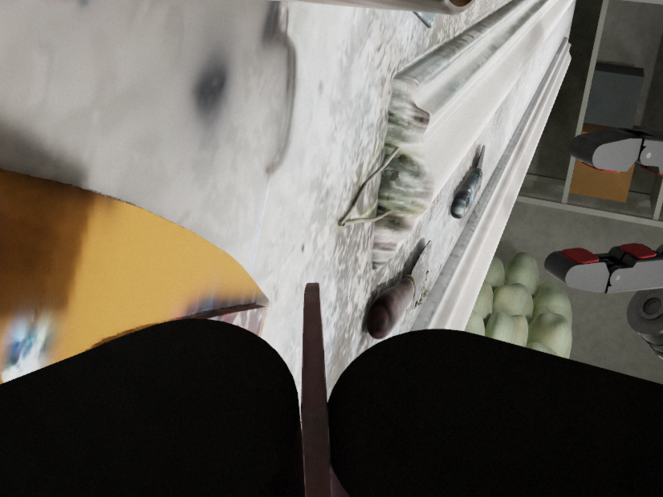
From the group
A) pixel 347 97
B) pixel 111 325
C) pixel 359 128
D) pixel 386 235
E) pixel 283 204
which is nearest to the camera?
pixel 111 325

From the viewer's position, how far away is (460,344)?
0.09 metres

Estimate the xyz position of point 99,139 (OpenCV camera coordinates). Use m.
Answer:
(-0.056, -0.026, 0.198)

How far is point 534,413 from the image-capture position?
0.284 feet

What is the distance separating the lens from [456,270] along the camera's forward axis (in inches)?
34.46

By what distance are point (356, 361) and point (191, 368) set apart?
0.02 metres

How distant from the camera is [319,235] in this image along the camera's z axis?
0.40 meters

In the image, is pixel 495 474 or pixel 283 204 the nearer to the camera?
pixel 495 474

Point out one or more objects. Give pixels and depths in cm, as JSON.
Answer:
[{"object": "white molding", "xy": [453, 314], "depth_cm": 86.1}, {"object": "flat mauve shard", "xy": [312, 431], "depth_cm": 7.6}, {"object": "scraper", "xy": [388, 312], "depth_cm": 53.4}, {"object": "putty knife", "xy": [462, 199], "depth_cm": 82.1}]

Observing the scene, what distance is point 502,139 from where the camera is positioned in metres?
1.23

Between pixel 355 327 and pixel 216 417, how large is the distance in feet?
1.42

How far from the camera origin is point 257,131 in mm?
294

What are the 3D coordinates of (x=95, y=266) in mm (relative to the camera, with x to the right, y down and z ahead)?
(-58, 4, 202)

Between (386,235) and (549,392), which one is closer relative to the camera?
(549,392)

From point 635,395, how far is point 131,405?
0.05 m

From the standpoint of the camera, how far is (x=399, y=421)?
0.09 m

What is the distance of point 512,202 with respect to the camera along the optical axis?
1.25 meters

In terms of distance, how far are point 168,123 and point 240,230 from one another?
0.07 m
